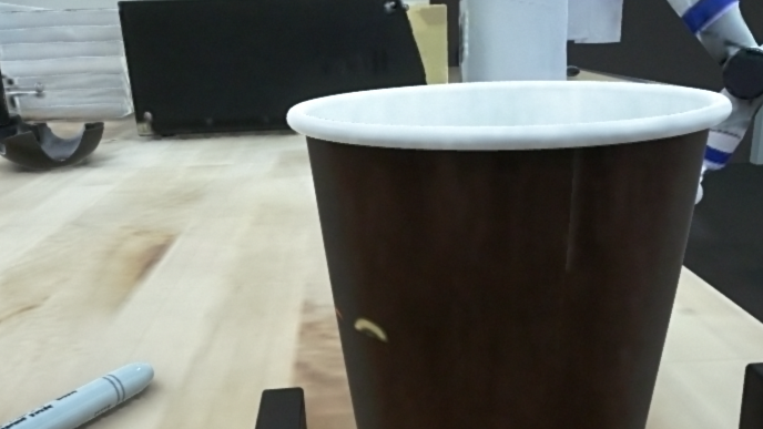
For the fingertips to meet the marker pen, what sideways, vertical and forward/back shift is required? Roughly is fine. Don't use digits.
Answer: Thirteen centimetres to the left, five centimetres down, eight centimetres forward.
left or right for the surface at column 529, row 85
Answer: Right.
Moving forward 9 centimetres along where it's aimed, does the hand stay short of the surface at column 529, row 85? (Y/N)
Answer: N.
